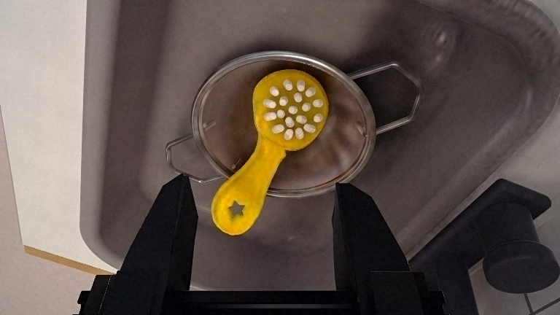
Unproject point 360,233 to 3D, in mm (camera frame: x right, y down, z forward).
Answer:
(23, 22, 116)

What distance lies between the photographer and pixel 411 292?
0.099 meters

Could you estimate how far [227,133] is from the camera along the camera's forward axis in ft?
0.794

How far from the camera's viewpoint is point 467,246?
0.206m

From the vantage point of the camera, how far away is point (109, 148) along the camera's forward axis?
20.4 cm

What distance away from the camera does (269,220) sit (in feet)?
1.019

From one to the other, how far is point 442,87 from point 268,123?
0.093 metres

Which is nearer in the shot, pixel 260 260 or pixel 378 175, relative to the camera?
pixel 378 175

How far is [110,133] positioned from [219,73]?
62 millimetres

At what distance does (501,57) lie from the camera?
16.3cm

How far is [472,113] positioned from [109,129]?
17.0cm

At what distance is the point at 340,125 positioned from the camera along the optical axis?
23.3 cm

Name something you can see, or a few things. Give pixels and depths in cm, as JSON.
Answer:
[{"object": "yellow dish brush", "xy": [278, 122], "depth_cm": 21.5}]

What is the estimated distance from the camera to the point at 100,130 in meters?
0.190

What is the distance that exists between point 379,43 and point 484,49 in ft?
0.163

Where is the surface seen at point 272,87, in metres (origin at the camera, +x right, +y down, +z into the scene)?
(-0.004, -0.036, 0.207)

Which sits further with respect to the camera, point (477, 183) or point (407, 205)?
point (407, 205)

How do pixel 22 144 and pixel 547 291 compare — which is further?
pixel 22 144
